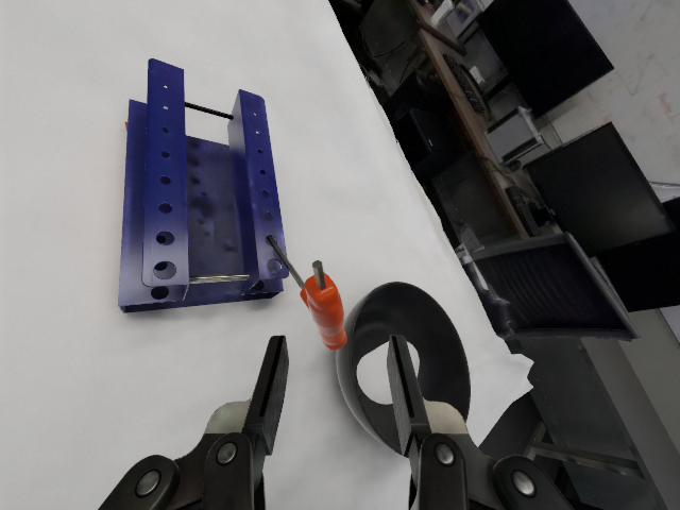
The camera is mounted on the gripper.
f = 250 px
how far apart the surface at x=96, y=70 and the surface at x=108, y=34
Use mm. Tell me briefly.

The straight-line distance between the surface at x=96, y=70 and the surface at x=108, y=34 is 58 millimeters.

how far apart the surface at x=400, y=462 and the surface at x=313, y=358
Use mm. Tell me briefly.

The straight-line distance between the surface at x=400, y=462 and the surface at x=313, y=358 is 152 millimeters.

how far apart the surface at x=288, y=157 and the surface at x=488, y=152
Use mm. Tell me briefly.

The straight-line distance between the surface at x=288, y=157 and the surface at x=488, y=152 is 1529 millimeters.

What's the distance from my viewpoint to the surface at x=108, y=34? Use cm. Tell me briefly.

The surface at x=108, y=34 has a depth from the camera of 27.1 centimeters.

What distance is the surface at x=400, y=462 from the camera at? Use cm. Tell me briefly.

In camera coordinates, the surface at x=400, y=462 has a depth of 27.8 centimeters.

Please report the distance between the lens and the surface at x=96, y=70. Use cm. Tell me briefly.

Along the camera's viewing axis, the surface at x=96, y=70 is 25.1 centimeters out.

